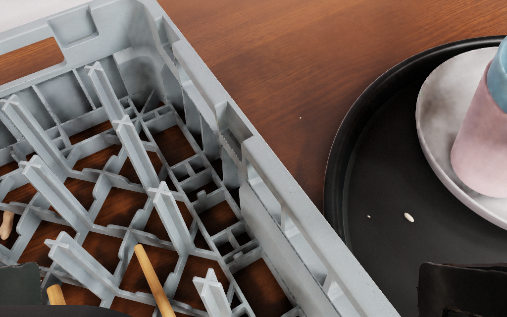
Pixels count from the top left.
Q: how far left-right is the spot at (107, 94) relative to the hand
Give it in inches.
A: Estimate: 4 in left.
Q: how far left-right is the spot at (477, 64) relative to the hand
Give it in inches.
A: Estimate: 8 in right.
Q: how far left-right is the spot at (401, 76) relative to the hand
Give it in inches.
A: Estimate: 5 in right.
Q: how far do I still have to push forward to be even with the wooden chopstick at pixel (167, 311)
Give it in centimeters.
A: That'd be 12 cm.
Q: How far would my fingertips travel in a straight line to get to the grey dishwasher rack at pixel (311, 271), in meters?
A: Approximately 0.12 m.
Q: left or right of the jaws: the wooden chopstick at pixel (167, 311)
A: That's left.
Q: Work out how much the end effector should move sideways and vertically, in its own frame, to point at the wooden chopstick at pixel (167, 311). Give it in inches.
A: It's 2 in left and 3 in down.
